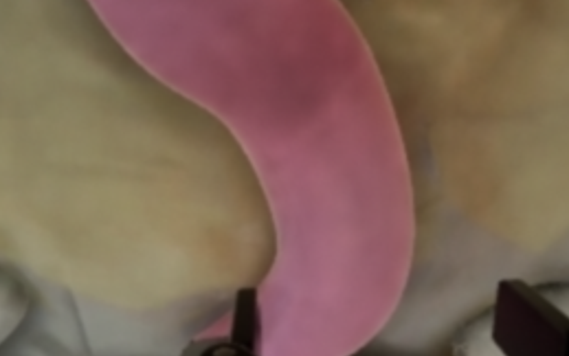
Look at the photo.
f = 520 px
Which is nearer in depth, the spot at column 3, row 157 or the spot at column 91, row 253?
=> spot at column 3, row 157
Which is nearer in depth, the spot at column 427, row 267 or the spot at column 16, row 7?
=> spot at column 16, row 7
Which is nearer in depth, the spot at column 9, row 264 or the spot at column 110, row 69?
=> spot at column 110, row 69
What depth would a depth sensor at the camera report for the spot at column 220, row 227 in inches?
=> 8.4
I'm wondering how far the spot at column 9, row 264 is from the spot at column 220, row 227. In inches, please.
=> 3.9
